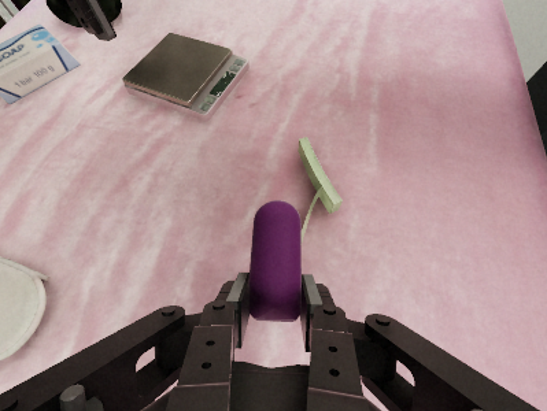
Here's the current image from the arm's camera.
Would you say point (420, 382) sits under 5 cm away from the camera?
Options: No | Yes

No

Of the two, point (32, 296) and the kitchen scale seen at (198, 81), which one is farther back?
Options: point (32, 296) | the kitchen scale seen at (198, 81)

the kitchen scale seen at (198, 81)

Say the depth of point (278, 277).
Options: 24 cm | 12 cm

12 cm

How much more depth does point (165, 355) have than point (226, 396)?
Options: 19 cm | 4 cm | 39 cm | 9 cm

4 cm

